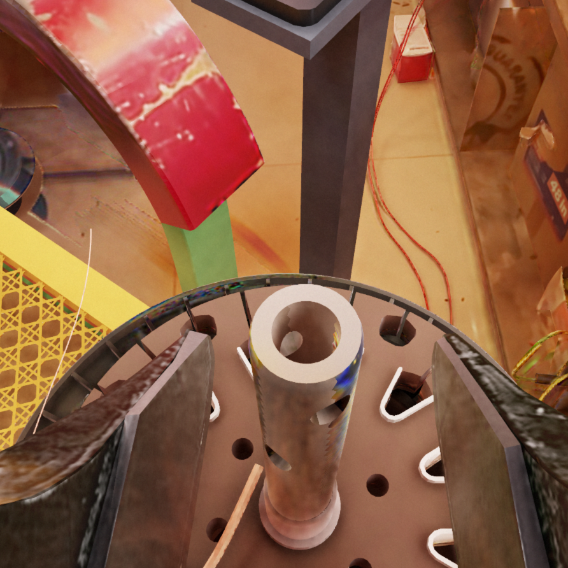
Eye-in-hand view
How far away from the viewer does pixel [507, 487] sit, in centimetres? 8.8 centimetres.
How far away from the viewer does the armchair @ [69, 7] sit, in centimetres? 23.8 centimetres.
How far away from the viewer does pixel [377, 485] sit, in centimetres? 17.9 centimetres.
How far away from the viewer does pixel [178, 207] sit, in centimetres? 26.6 centimetres.
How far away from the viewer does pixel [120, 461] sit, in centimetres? 9.5 centimetres.
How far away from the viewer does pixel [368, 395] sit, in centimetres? 18.1 centimetres.
